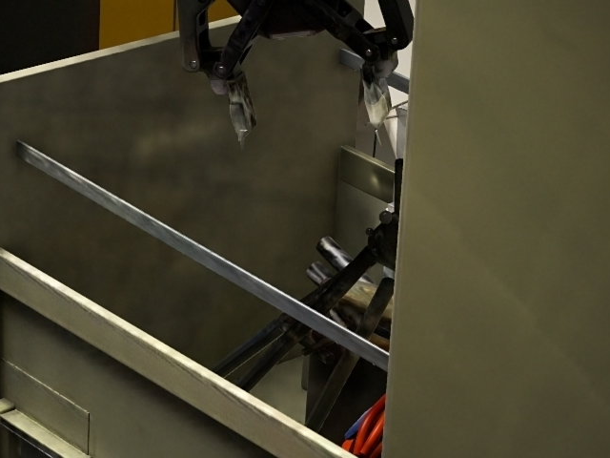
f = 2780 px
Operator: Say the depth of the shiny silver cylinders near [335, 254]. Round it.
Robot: 2.1 m
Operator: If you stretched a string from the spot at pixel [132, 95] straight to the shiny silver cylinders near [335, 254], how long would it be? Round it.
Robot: 0.2 m
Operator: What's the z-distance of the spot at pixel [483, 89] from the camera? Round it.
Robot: 1.5 m
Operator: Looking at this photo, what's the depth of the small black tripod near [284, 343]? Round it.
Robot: 1.9 m
